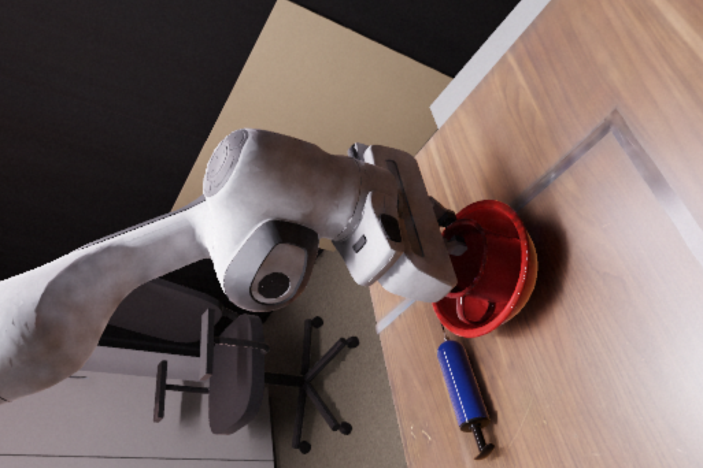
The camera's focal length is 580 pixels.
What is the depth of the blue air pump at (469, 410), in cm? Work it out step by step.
Real size ≈ 14.5 cm
Opposite edges: (446, 340), (486, 458)
Apparent size = √((486 - 446)² + (458 - 340)²) = 125 px
Distance from the camera = focal length · real size / apparent size = 580 · 14.5 / 125 = 67.3 cm
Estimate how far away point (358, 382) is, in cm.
250.8
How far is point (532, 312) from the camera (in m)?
0.661
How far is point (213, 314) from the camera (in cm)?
221.5
